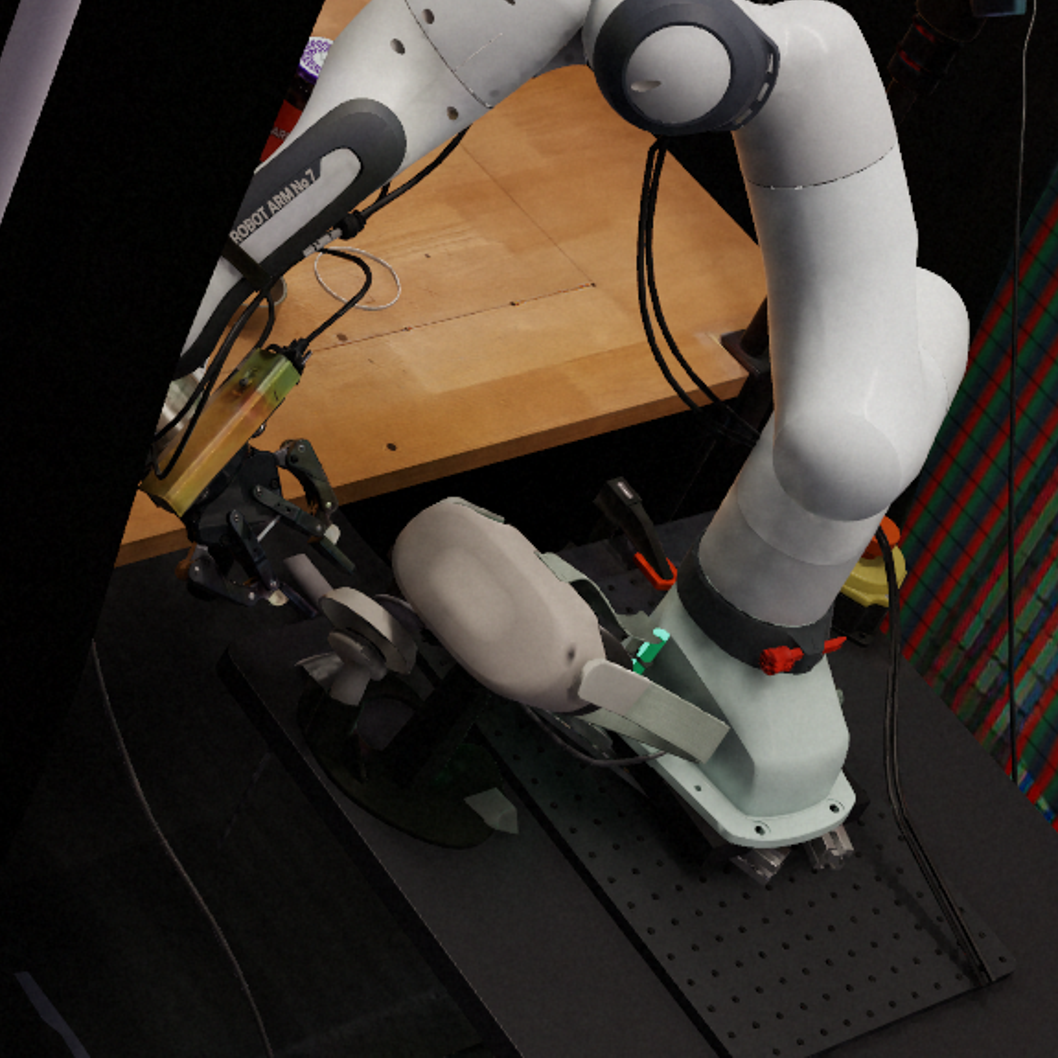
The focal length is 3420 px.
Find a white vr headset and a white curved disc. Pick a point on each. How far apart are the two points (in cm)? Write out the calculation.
White vr headset: pixel (530, 611), depth ≈ 244.2 cm
White curved disc: pixel (354, 641), depth ≈ 255.2 cm
Offset in the image plane ≈ 12.9 cm
Depth offset = 255.2 − 244.2 = 11.0 cm
Distance = √(offset in the image plane² + depth offset²) = √(12.9² + 11.0²) = 17.0 cm
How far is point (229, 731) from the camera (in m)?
3.787
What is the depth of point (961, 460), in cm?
351.0
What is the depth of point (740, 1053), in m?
2.496
